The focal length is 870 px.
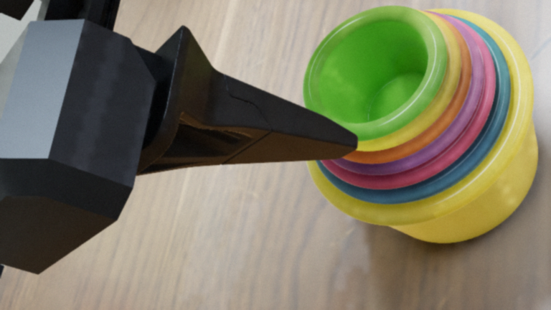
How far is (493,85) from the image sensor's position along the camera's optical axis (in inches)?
11.23

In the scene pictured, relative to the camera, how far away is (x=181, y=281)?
391 millimetres

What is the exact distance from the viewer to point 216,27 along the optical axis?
456 mm

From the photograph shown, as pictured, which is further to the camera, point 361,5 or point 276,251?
point 361,5

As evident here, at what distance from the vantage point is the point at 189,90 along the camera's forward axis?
199 millimetres

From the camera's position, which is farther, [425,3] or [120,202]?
[425,3]

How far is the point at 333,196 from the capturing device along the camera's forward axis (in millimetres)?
309

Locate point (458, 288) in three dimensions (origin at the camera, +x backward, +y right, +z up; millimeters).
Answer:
(-322, 68, -49)

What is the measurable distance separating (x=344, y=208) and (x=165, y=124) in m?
0.130

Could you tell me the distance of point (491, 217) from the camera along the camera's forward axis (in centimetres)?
31.3

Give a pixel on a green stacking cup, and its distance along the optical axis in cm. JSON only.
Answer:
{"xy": [352, 85], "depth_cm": 31.2}

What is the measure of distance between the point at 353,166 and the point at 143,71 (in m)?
0.120

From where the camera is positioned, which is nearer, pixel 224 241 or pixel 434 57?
pixel 434 57

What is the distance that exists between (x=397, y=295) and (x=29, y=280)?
0.668 feet

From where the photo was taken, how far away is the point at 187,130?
0.231 meters

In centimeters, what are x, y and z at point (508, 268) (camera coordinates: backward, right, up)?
(-31.6, 8.4, -4.1)

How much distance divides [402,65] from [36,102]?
6.58 inches

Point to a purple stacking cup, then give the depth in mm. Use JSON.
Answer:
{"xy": [453, 128], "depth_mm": 278}

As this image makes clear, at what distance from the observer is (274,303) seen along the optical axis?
0.361 metres
